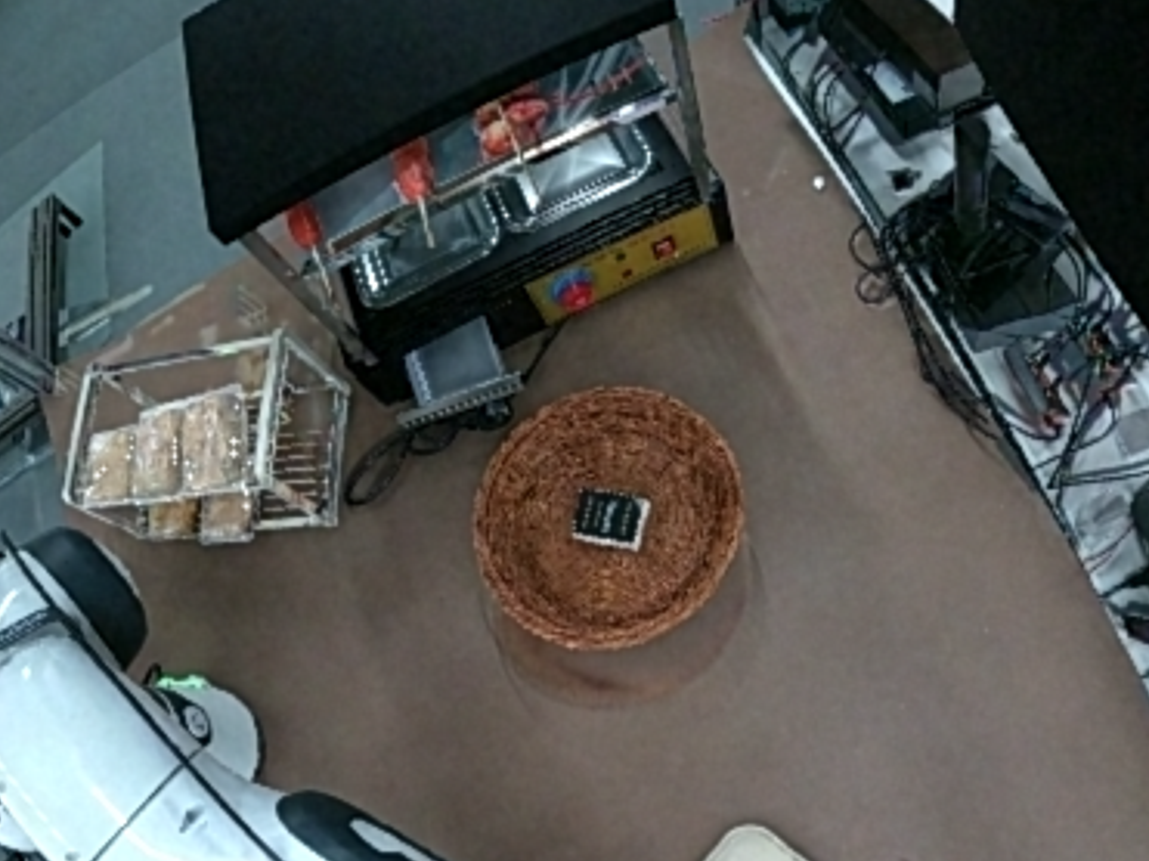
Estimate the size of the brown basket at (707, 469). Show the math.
Actual size: about 29.7 cm
Edge pixels: (473, 518), (743, 518)
Apparent size = 743 - 473 = 270 px
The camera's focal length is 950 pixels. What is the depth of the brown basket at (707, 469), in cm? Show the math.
Distance = focal length * actual size / apparent size = 950 * 29.7 / 270 = 104.5 cm
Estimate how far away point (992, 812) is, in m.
0.906
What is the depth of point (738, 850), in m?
0.926
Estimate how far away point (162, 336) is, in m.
1.256
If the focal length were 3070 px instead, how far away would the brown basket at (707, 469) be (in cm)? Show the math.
Distance = focal length * actual size / apparent size = 3070 * 29.7 / 270 = 337.7 cm
